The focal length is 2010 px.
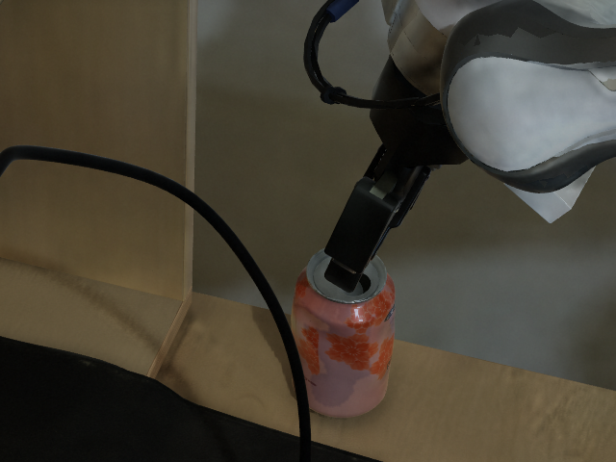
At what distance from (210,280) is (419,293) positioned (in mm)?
208

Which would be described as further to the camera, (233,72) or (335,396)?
(233,72)

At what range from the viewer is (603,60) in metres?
0.96

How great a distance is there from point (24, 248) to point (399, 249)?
488mm

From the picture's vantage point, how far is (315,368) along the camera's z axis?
136.7 centimetres

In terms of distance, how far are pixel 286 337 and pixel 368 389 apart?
0.27 meters

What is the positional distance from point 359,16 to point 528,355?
1.294 feet

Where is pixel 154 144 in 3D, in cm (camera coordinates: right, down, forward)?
(-10.4, -5.8, 135.7)

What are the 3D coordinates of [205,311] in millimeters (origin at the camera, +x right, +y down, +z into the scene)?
(-75, 59, 1467)

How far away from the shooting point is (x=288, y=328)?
1.10m

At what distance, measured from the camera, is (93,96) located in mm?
1344

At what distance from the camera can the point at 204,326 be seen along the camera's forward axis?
1.46 meters

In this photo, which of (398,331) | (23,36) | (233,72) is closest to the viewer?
(23,36)

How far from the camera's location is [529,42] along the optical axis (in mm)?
986

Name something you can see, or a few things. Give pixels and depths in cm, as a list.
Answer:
- black desk lamp [155, 177]: 99.1 cm

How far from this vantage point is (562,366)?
1.89 m

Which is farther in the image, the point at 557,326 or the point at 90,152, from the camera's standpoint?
the point at 557,326

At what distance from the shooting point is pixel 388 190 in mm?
1197
